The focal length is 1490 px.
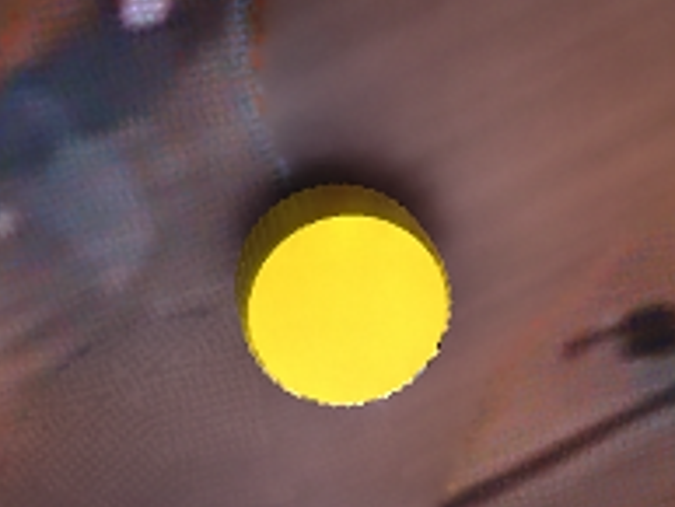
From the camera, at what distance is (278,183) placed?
0.22 m

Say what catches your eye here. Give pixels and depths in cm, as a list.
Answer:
- yellow bottle cap (327, 288): 21.5 cm

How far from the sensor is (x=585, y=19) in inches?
8.77

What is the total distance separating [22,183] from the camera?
0.716ft

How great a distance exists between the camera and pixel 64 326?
22.6 centimetres

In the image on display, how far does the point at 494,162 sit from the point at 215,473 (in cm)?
6.6

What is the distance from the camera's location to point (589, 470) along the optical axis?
24.5cm

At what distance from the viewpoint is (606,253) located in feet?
0.77

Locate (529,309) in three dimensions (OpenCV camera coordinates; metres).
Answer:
(0.030, 0.009, 0.235)

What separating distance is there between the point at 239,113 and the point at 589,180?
0.179 feet

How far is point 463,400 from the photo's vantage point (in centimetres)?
23.8

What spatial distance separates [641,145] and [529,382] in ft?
0.14

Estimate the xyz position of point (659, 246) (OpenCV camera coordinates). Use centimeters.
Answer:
(4.9, -0.1, 23.5)

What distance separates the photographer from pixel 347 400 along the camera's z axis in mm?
220

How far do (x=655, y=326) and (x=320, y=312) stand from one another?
5.7 centimetres
